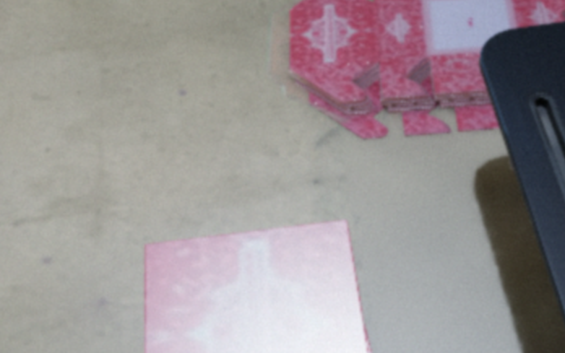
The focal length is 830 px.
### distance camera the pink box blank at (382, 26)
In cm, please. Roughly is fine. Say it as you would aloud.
one hundred forty-one centimetres

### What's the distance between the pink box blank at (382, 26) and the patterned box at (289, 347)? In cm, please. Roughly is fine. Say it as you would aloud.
ninety-seven centimetres

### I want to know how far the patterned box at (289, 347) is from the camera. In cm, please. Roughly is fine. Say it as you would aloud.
fifty-two centimetres

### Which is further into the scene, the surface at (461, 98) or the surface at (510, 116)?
the surface at (461, 98)

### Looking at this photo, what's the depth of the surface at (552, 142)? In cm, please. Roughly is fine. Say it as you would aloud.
ninety-eight centimetres

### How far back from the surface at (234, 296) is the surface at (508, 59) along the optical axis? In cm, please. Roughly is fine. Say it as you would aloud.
forty-nine centimetres

